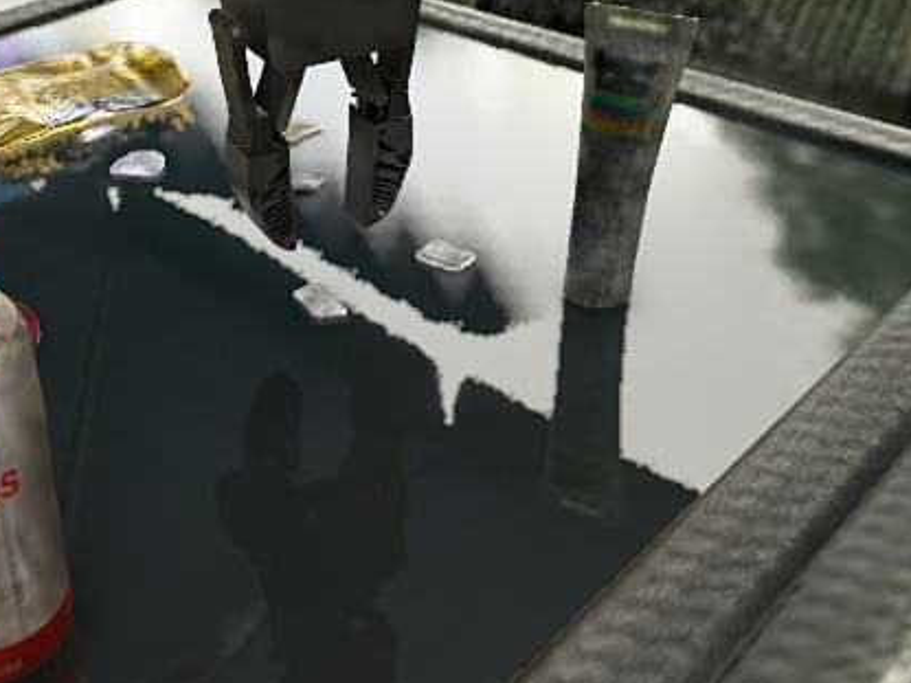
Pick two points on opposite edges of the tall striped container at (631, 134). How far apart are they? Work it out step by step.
Real span ≈ 15.6 cm
Endpoints: (617, 304), (642, 11)
Span in the image = √((642 - 617)² + (304 - 11)²) = 294 px
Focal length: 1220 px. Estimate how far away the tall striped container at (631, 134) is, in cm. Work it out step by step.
Depth = focal length × real span / span in the image = 1220 × 15.6 / 294 = 64.7 cm
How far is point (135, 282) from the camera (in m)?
0.685
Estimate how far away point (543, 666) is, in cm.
44.5
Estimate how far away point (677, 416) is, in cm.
57.1
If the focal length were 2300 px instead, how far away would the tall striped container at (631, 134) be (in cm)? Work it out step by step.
Depth = focal length × real span / span in the image = 2300 × 15.6 / 294 = 122.0 cm
